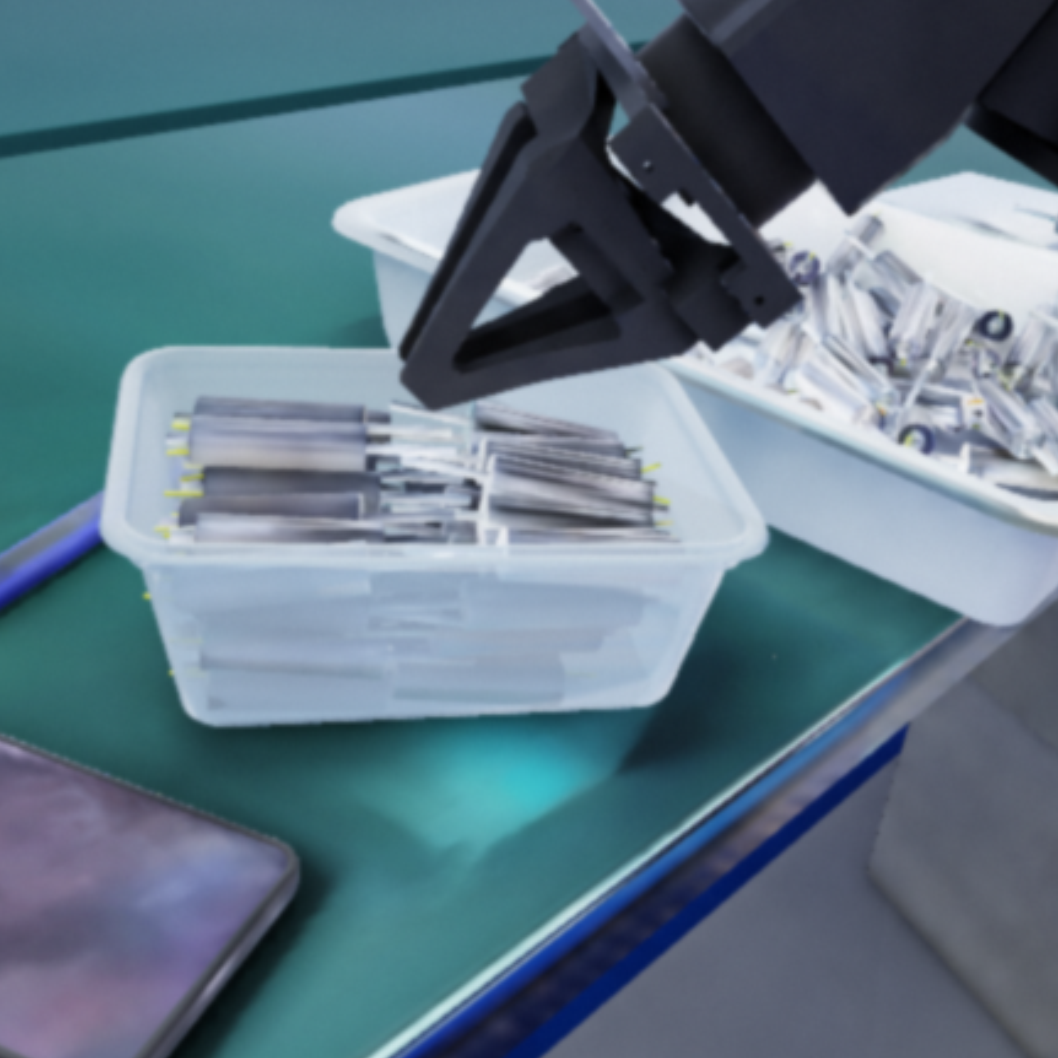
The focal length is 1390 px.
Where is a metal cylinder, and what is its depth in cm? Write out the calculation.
Position in the image: (339, 447)
Edges: (167, 439), (456, 449)
Apparent span = sqrt((456 - 167)**2 + (449 - 439)**2) = 289 px
Real span ~ 8.3 cm
Depth = focal length * real span / apparent span = 1390 * 8.3 / 289 = 39.9 cm
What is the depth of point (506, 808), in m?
0.379
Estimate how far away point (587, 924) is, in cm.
35.2
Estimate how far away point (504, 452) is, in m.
0.424
